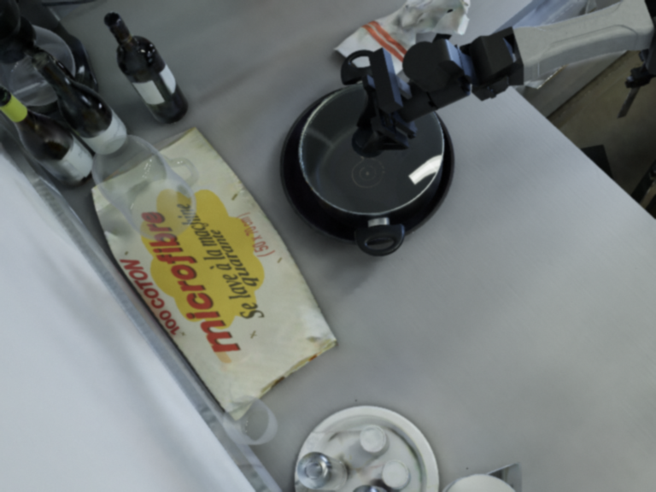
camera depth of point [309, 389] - 1.31 meters
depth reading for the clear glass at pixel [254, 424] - 1.30 meters
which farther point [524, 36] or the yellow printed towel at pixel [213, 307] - the yellow printed towel at pixel [213, 307]
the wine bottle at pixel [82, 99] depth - 1.34 meters
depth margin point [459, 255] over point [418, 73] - 0.28 meters
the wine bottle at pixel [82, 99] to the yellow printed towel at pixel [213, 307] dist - 0.43 meters
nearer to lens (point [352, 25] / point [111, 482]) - point [111, 482]
